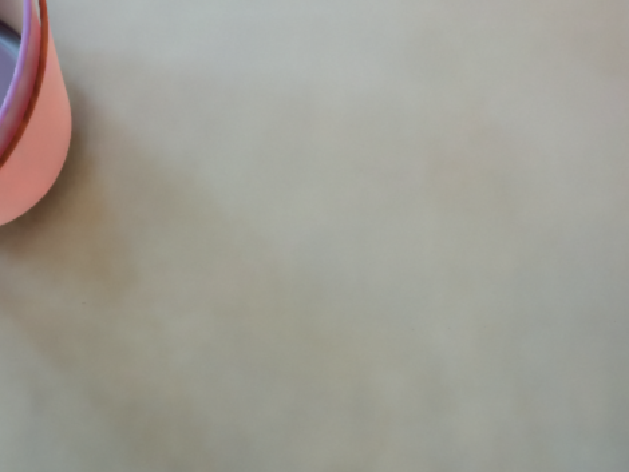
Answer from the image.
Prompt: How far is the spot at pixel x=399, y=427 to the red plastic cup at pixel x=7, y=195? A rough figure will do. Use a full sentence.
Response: The segment joining the spot at pixel x=399, y=427 and the red plastic cup at pixel x=7, y=195 has a length of 12 cm.

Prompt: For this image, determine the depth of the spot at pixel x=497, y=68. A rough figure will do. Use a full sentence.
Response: The z-distance from the camera to the spot at pixel x=497, y=68 is 25 cm.

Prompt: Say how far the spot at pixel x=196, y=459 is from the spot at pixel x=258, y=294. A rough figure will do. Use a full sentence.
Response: A string stretched from the spot at pixel x=196, y=459 to the spot at pixel x=258, y=294 would measure 5 cm.

